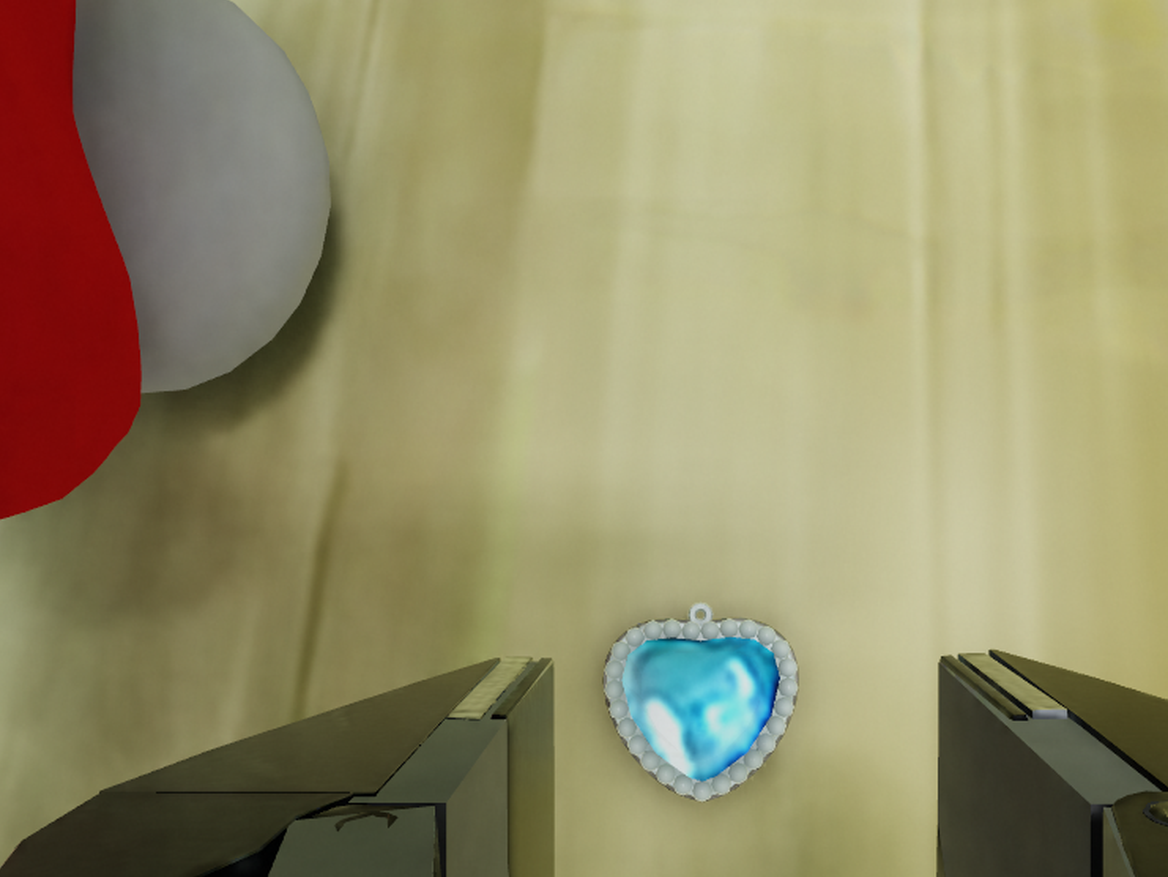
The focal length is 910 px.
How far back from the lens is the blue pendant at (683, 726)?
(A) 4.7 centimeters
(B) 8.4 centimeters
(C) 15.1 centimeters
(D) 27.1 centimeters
(C)
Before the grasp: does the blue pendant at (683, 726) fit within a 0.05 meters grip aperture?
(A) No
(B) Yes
(B)
